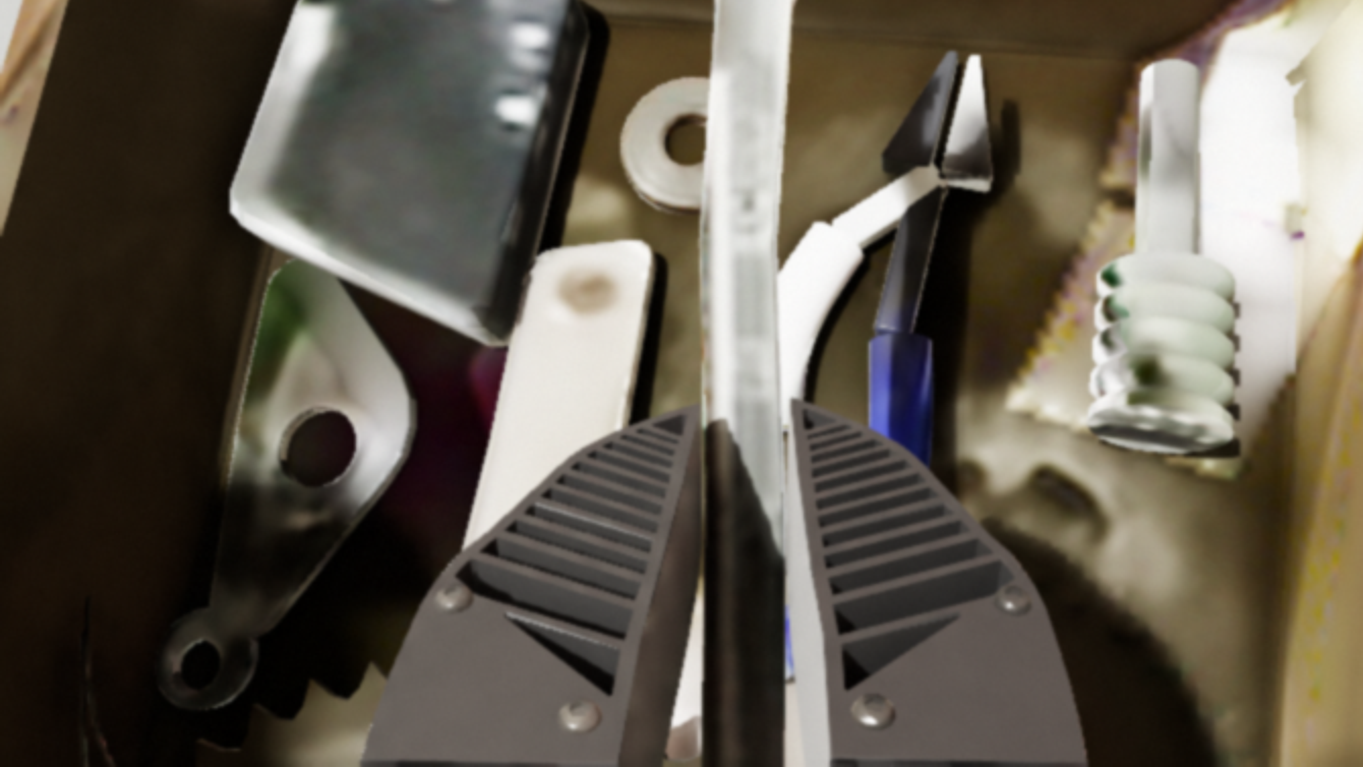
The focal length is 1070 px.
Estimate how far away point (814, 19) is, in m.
0.283
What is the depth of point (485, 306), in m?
0.252
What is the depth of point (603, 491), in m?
0.129
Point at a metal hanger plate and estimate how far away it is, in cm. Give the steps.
Position in the image: (293, 534)
Opposite edges: (241, 691), (358, 303)
Size in pixels = sqrt((358 - 241)^2 + (691 - 303)^2) = 405 px
Physical size ≈ 9.7 cm
Distance = focal length * physical size / size in pixels = 1070 * 9.7 / 405 = 25.6 cm
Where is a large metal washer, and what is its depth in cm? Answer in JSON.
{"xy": [666, 192], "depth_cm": 27.6}
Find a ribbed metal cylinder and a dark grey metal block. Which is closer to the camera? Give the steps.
Ribbed metal cylinder: pixel (1180, 359), depth ≈ 22.1 cm
Dark grey metal block: pixel (352, 121), depth ≈ 26.9 cm
Depths: 22.1 < 26.9
Answer: ribbed metal cylinder
